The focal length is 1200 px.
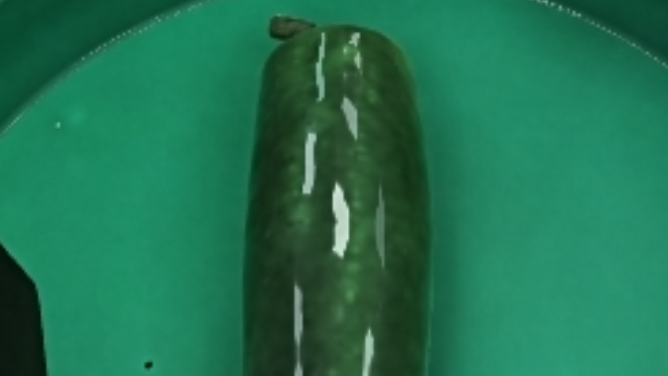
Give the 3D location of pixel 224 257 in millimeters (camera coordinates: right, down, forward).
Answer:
(-20, 13, 216)

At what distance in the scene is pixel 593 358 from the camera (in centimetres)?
20.3

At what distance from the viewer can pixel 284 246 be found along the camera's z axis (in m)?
0.18

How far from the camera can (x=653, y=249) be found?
0.21 metres

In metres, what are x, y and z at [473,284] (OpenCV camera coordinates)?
(0.024, 0.017, 0.211)

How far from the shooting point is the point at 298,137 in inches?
7.64

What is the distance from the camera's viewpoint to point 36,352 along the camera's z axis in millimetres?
70

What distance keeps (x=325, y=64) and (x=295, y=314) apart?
46 millimetres

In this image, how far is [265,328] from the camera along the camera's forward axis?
18.1 cm

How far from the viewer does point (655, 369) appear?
0.20 metres

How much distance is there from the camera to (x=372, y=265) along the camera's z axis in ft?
0.60

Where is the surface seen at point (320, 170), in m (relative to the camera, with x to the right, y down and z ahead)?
(-0.002, -0.003, 0.189)

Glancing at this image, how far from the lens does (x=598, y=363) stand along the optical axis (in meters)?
0.20
